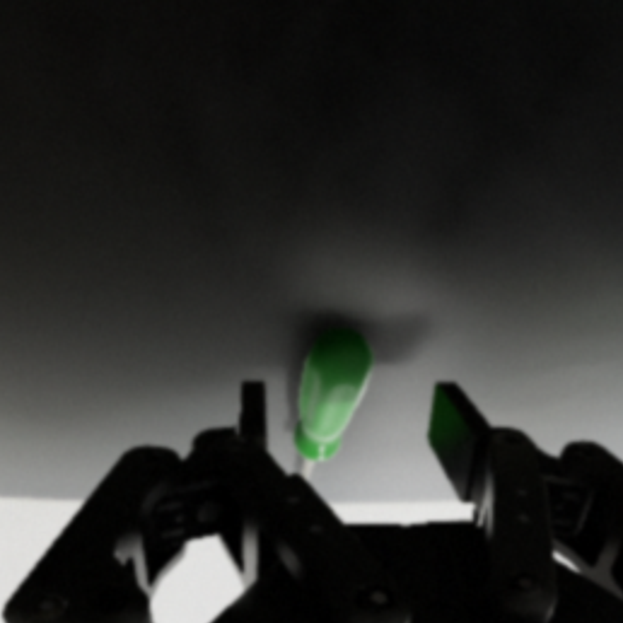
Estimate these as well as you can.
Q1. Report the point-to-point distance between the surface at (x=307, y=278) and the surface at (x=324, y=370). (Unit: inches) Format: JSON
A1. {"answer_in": 1.3}

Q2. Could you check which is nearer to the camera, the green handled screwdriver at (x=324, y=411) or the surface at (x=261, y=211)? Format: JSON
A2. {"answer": "surface at (x=261, y=211)"}

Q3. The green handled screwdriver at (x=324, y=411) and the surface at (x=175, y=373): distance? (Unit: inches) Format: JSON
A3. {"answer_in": 2.6}

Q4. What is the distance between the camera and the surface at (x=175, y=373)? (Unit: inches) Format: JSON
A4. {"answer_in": 8.7}

